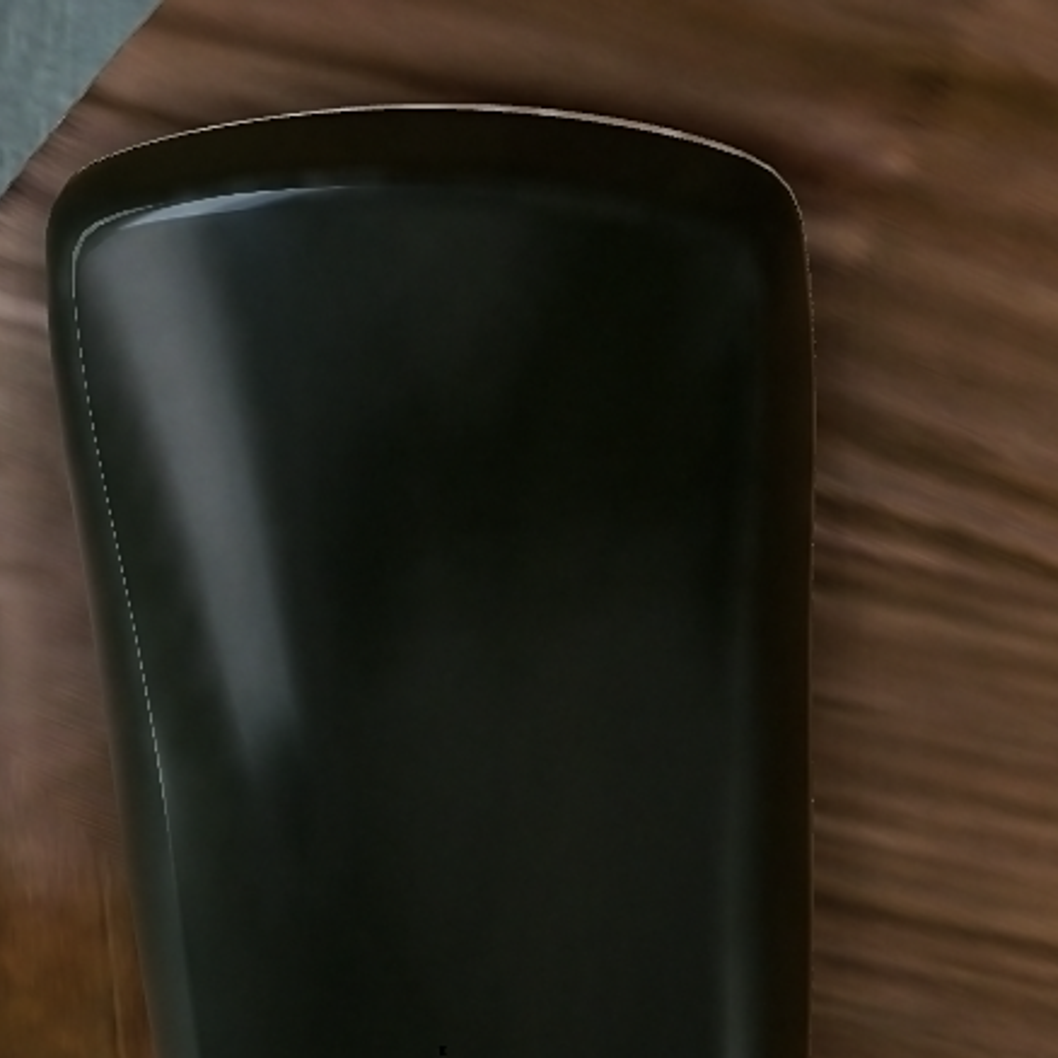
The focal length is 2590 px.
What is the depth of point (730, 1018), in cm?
22.7
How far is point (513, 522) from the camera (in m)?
0.20
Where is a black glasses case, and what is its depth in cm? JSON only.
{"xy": [385, 361], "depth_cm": 19.8}
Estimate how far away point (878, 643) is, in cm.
24.0
